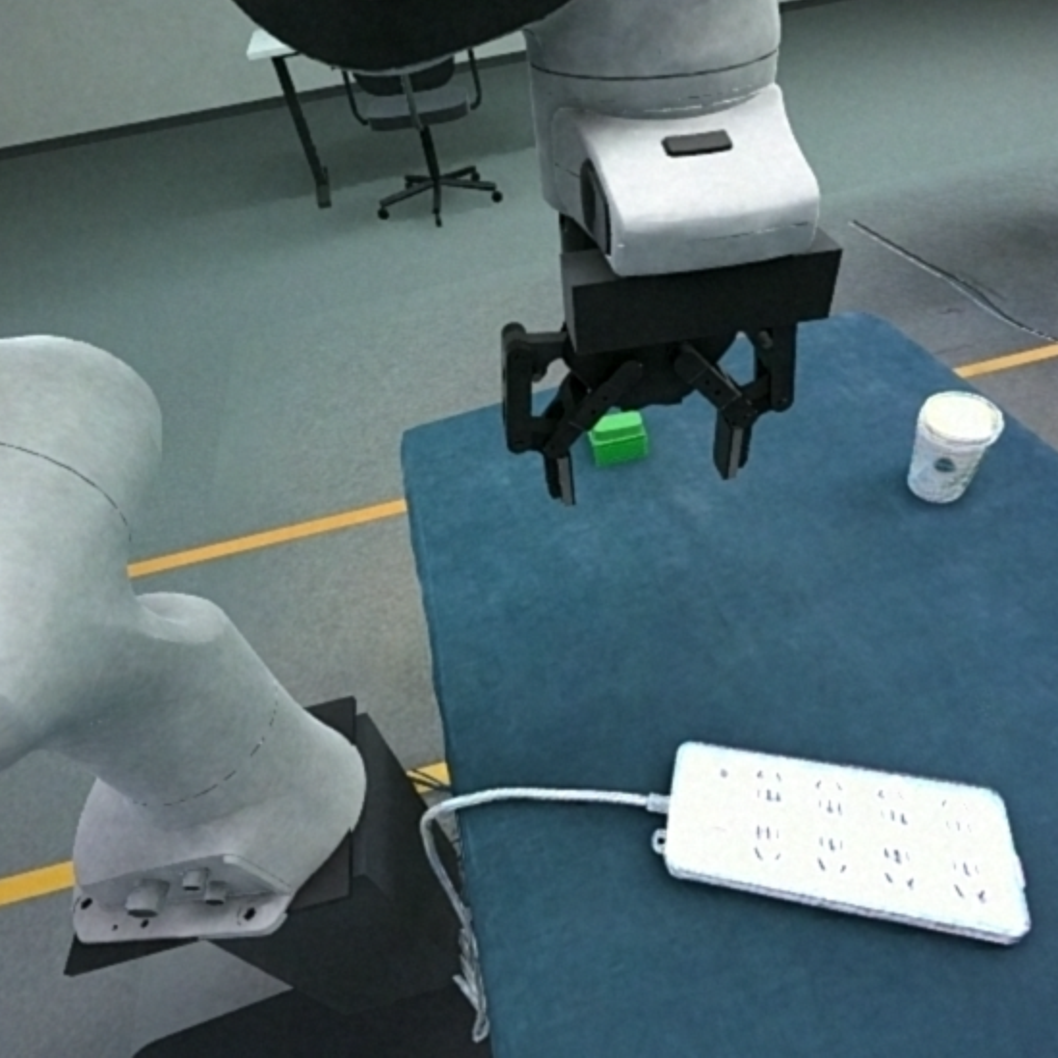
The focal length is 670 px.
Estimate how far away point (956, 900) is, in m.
0.438
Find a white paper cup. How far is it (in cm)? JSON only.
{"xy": [937, 467], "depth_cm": 69.0}
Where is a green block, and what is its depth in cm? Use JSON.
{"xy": [621, 436], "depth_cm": 80.4}
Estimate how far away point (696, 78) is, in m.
0.208
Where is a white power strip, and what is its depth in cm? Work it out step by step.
Position in the image: (829, 846)
Edge pixels: (830, 909), (858, 765)
Span in the image = sqrt((858 - 830)^2 + (909 - 765)^2) = 147 px
Real span ≈ 10.2 cm
Distance from the camera = focal length * real span / span in the image = 670 * 10.2 / 147 = 46.5 cm
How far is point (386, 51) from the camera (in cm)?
19.0
